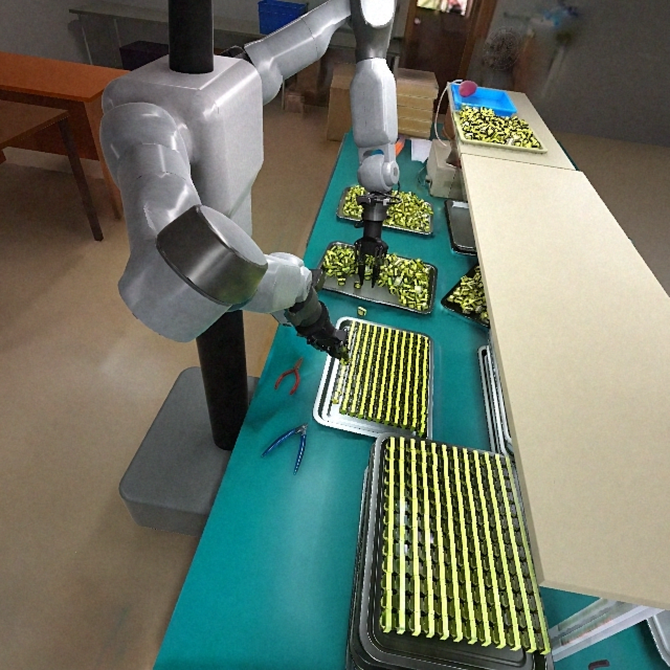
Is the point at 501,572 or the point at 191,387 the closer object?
the point at 501,572

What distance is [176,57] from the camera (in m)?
0.710

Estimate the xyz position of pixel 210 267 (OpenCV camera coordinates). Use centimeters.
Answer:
(-10.5, -5.7, 36.7)

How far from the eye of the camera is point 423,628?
2.012 feet

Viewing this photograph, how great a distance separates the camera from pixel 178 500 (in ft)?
4.362

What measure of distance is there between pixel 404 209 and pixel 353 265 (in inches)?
17.37

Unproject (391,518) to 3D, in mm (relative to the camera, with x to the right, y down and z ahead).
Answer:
(93, 306, 724)

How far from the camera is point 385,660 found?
0.594 metres

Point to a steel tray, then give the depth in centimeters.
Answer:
(356, 425), 100.3 centimeters

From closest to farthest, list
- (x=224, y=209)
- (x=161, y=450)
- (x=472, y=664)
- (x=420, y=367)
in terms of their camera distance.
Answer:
(x=472, y=664) < (x=224, y=209) < (x=420, y=367) < (x=161, y=450)

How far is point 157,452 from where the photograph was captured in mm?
1440

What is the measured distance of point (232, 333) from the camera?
1.124 meters

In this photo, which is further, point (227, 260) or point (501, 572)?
point (501, 572)

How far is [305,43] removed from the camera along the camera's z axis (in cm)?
93.2

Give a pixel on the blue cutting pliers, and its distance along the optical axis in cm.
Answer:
(290, 432), 95.3 cm

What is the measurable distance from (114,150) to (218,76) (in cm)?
28.0

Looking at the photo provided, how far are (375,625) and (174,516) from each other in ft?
3.025

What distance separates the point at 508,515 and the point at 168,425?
1.168 m

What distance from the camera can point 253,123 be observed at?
2.787 feet
